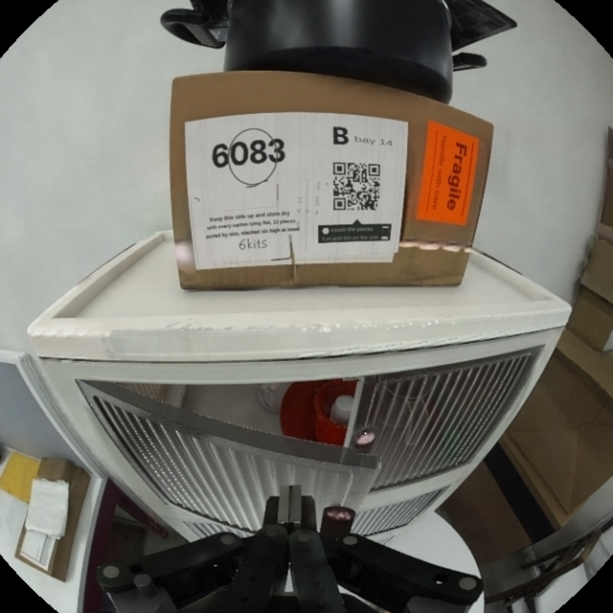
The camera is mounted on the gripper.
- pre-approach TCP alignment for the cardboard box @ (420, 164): right: 9.3 cm, up: 21.5 cm
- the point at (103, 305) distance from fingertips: 19.4 cm
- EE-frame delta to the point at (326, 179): right: 2.1 cm, up: 19.4 cm, forward: 2.8 cm
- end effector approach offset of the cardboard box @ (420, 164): 2.9 cm
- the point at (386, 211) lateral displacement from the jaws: right: 6.7 cm
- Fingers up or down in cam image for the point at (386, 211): up
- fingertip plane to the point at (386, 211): 4.6 cm
